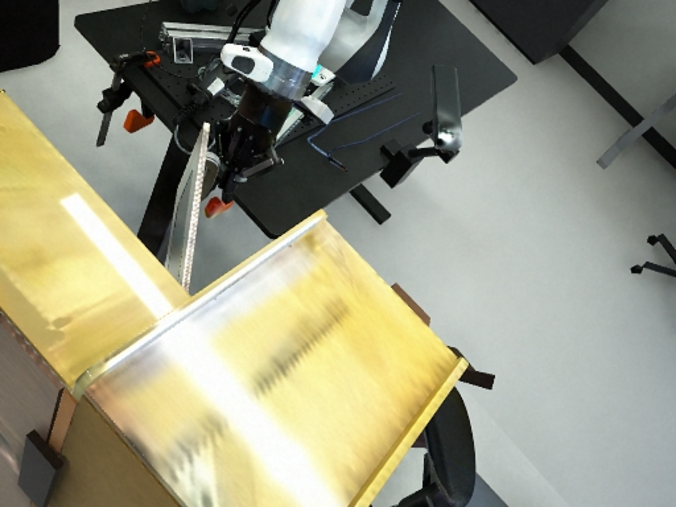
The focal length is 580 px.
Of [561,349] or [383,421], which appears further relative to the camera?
[561,349]

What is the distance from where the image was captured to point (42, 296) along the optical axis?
0.59 m

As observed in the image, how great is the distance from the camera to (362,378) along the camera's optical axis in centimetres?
68.8

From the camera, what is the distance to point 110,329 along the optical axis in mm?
601

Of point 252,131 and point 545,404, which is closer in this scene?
point 252,131

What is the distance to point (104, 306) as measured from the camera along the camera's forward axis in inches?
24.08

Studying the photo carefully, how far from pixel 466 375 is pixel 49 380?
994 millimetres

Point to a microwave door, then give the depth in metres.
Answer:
[189, 184], 0.834 metres

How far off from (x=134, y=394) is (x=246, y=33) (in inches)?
37.14

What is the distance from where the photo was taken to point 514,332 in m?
2.37

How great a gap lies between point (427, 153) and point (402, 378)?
60.8 cm

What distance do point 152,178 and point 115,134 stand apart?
0.21 m

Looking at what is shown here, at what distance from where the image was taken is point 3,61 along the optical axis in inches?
73.40

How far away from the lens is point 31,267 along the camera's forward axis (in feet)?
1.96

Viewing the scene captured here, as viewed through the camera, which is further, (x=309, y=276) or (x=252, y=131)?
(x=252, y=131)

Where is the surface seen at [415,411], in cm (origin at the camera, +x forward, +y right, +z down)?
(69.8, 9.3, 19.1)

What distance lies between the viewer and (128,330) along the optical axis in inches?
24.00

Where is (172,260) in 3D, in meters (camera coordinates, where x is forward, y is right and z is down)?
(0.811, -0.233, 0.010)
